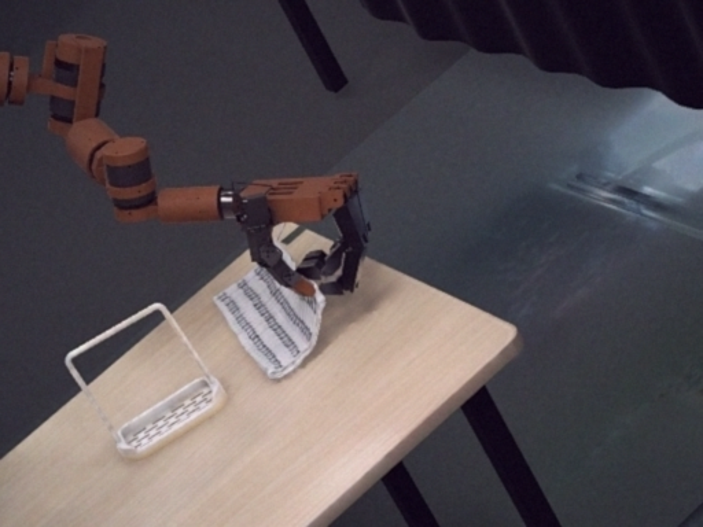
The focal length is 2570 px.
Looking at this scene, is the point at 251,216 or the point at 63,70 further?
the point at 63,70

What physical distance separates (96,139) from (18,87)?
0.180m

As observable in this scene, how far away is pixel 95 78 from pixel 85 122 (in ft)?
0.248

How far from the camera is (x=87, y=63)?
3.824m

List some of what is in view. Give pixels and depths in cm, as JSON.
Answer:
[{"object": "small white towel rack", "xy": [206, 390], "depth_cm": 363.2}, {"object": "white dish towel", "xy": [282, 345], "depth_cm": 364.1}]

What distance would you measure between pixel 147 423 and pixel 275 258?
0.311m

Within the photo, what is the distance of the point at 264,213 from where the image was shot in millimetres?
3540

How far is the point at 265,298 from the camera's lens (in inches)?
147.60

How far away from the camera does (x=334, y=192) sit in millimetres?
3546

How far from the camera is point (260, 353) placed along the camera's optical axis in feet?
11.978

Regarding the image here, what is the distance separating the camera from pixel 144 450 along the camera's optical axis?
358.4 centimetres

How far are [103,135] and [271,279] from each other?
323mm

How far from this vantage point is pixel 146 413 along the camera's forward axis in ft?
11.905

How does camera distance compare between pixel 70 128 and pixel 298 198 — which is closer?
pixel 298 198

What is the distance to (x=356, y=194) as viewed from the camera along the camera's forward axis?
3.617 meters

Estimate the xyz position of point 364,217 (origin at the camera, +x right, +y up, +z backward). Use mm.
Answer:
(18, 65, -3628)

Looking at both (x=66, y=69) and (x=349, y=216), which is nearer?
(x=349, y=216)

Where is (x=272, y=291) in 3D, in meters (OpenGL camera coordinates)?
(-0.115, -0.041, -3.748)
